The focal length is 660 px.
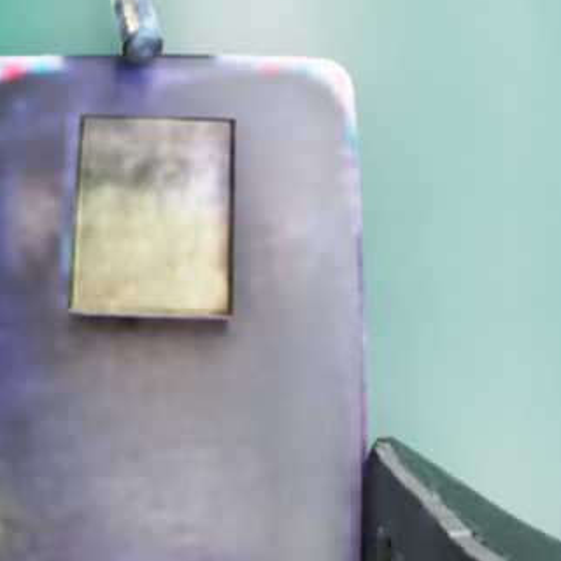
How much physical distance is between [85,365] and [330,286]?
37 mm

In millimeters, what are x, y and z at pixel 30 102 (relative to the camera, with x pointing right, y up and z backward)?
(-38, 27, -93)

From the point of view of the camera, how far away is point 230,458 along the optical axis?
3.61 inches

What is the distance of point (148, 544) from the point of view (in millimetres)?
89

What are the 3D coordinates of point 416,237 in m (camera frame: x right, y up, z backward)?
(0.028, 0.009, -0.135)

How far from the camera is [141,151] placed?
8.6 cm

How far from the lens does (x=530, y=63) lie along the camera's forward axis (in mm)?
142

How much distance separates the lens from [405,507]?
78 millimetres

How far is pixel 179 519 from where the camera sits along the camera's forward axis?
0.090m

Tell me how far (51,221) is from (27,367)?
0.021 m

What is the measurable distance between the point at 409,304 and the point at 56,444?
0.249 feet

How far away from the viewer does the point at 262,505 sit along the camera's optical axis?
3.61 inches

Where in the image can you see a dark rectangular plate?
[160,495]

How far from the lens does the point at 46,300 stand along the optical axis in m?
0.090
